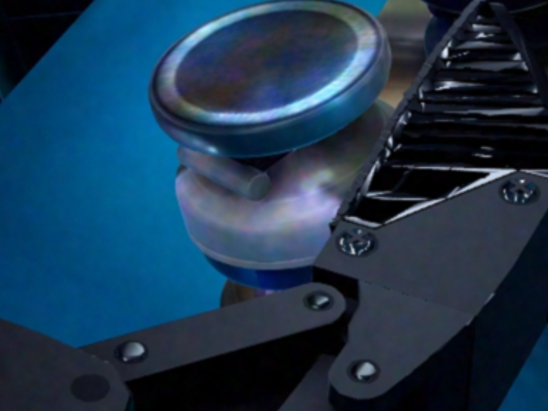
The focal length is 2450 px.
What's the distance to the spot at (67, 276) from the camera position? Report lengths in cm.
78.0 cm.
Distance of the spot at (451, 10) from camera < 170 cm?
Yes.
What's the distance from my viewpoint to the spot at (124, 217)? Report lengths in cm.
80.0 cm.
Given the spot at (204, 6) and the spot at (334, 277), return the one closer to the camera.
The spot at (334, 277).
